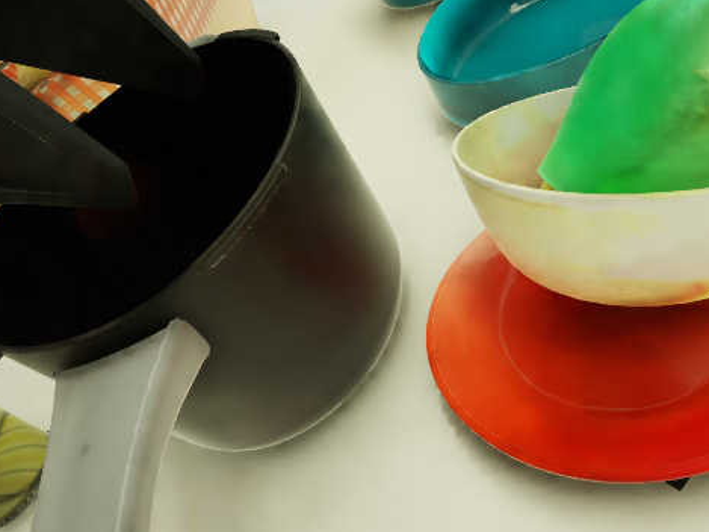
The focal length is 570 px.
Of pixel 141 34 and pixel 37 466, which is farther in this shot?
pixel 37 466

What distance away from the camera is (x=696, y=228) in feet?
0.32

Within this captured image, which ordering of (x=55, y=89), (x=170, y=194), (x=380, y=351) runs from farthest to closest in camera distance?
(x=55, y=89) → (x=170, y=194) → (x=380, y=351)

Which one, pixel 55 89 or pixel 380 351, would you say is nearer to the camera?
pixel 380 351

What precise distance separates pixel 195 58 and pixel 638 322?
13.4 cm

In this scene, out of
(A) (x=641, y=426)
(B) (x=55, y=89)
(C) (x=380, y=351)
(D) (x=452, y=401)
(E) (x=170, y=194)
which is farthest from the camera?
(B) (x=55, y=89)

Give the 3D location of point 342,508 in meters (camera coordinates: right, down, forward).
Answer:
(-0.003, 0.067, 0.156)

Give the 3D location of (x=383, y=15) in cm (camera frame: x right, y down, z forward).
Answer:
(1.9, -16.5, 38.1)

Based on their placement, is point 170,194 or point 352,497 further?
point 170,194

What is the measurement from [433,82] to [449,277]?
94mm

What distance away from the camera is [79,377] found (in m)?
0.13

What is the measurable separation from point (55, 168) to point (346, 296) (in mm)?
77

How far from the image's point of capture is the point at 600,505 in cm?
12.4

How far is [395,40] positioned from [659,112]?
25.4cm

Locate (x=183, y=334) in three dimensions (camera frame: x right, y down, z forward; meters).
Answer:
(-0.037, 0.015, 0.126)

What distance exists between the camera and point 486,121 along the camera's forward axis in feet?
0.51

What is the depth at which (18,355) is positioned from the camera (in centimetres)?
13.2

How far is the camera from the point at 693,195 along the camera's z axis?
9.4 cm

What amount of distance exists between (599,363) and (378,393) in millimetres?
65

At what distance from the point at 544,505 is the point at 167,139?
17.3cm

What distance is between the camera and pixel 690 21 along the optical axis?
0.11 meters

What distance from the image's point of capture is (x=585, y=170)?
13.0cm

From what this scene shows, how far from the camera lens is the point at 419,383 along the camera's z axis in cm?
17.0
